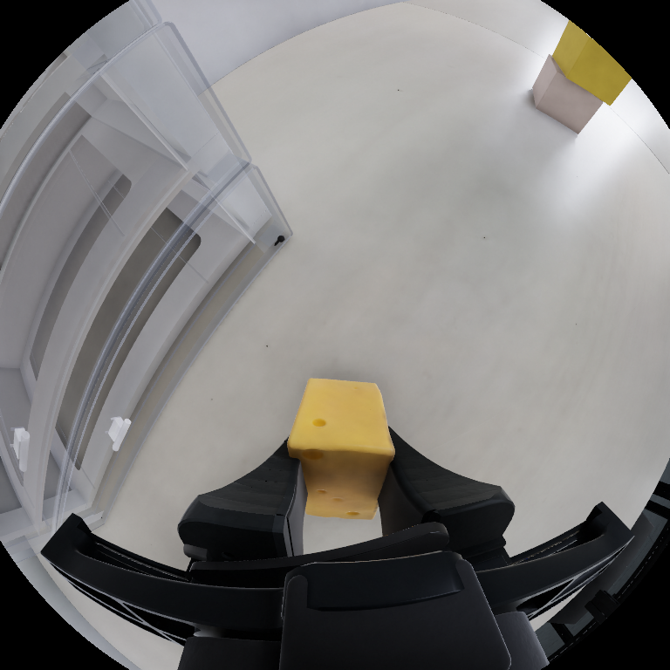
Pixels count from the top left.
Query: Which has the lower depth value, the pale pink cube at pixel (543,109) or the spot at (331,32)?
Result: the pale pink cube at pixel (543,109)
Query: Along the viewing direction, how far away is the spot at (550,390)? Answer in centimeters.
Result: 13.9 centimeters
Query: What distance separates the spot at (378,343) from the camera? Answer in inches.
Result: 6.1 inches
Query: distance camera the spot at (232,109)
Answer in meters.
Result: 0.191 meters
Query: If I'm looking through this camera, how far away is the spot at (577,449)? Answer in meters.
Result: 0.130 meters
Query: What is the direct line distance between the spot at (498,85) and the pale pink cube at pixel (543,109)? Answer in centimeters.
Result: 5.6 centimeters
